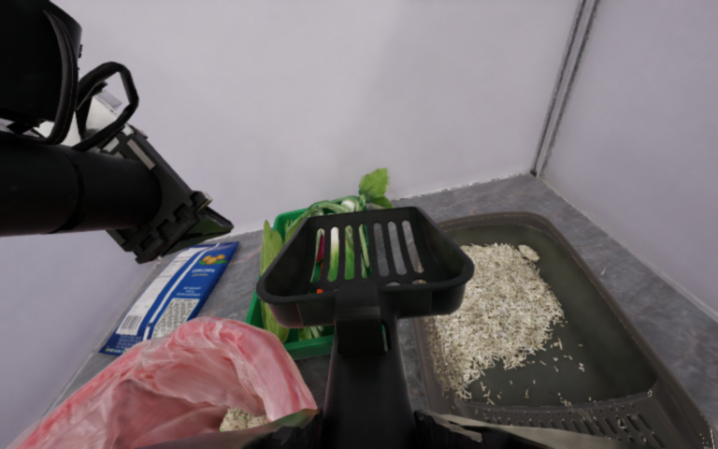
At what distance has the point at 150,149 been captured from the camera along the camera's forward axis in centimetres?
20.2

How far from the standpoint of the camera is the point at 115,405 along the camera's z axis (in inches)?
8.66

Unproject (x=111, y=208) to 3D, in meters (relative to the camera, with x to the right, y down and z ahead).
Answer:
(-0.167, -0.011, 0.162)

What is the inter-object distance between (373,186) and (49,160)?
1.671 feet

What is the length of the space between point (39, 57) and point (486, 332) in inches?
19.82

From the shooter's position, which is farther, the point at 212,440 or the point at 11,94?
the point at 11,94

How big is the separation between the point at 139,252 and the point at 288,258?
0.494ft

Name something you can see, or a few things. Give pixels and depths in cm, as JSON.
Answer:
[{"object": "green leaf sprig", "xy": [375, 188], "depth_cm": 59.5}, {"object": "black litter scoop", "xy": [366, 368], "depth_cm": 6.5}]

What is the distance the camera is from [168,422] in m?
0.265

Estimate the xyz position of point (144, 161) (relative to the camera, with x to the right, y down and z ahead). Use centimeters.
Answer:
(-17.4, -5.1, 19.5)

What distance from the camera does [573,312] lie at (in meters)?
0.376

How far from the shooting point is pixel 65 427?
0.206 metres

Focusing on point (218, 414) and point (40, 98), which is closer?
point (40, 98)

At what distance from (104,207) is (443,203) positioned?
2.052 ft

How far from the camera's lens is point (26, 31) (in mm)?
107

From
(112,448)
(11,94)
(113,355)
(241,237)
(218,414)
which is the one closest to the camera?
(11,94)

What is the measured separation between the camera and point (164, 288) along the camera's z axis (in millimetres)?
567

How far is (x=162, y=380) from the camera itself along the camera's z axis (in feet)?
0.807
